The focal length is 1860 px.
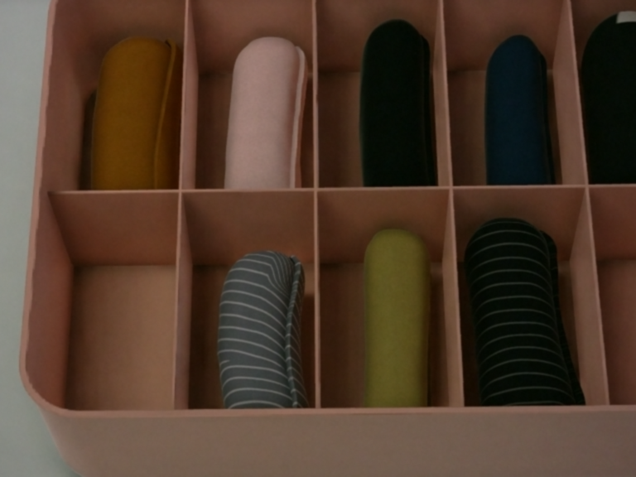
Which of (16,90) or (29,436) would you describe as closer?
(29,436)

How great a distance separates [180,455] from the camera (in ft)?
2.602

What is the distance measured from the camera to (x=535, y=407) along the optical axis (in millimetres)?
753

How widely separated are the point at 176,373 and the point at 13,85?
0.226m

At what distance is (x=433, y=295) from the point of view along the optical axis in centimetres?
87.0

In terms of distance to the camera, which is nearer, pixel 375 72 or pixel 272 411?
pixel 272 411

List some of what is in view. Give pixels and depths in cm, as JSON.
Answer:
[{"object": "black rolled underwear", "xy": [628, 113], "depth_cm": 84.6}, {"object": "dark blue rolled cloth", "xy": [515, 83], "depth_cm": 88.5}, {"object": "grey rolled cloth", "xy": [263, 344], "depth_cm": 80.6}, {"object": "light pink rolled cloth", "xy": [271, 96], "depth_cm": 88.2}, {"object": "olive yellow rolled cloth", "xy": [401, 275], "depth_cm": 82.9}, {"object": "black striped rolled cloth", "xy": [508, 330], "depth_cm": 80.3}]

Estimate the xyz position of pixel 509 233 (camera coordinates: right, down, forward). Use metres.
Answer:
(0.085, -0.002, 0.825)

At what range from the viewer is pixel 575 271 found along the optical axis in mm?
859

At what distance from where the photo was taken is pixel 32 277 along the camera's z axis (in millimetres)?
787

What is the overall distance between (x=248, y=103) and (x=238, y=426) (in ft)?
0.598

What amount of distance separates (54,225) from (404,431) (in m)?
0.189

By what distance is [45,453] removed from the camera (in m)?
0.834

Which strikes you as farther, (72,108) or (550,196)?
(72,108)

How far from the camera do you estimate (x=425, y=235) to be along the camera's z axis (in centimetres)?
85.8

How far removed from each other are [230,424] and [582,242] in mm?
185

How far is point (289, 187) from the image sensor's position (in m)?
0.863

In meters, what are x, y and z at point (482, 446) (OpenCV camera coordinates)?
(0.069, 0.088, 0.787)
